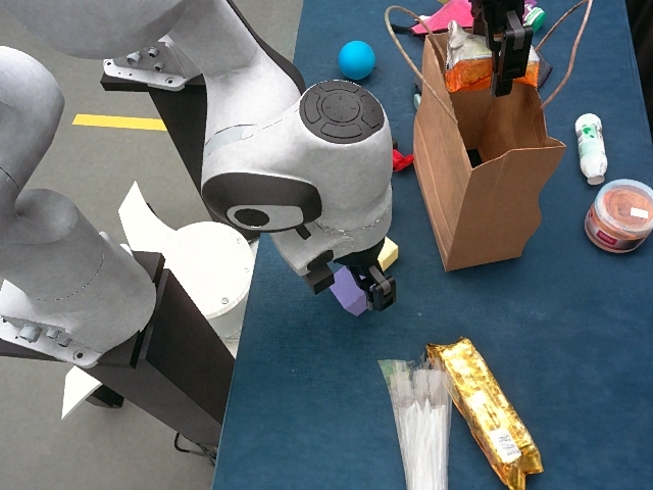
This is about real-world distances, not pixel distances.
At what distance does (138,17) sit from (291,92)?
0.750 ft

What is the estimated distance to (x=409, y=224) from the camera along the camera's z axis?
87.4 cm

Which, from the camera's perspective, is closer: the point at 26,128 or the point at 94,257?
the point at 26,128

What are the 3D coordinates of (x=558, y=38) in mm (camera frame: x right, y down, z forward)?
(407, -362, 1027)

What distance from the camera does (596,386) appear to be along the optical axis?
29.03 inches

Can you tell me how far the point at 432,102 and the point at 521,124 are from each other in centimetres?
11.2

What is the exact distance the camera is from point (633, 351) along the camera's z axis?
754 mm

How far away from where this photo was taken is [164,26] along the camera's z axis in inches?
14.80

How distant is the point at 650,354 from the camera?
75.0 centimetres

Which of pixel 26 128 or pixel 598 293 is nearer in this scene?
pixel 26 128

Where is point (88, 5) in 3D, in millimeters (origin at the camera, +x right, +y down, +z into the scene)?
(-134, -135, 330)

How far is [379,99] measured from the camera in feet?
3.267

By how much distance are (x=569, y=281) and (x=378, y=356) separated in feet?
0.939

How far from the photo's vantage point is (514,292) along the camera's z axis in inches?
31.78

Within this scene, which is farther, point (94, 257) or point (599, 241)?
point (599, 241)

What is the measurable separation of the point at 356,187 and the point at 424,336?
13.48 inches

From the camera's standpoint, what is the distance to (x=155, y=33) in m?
0.374
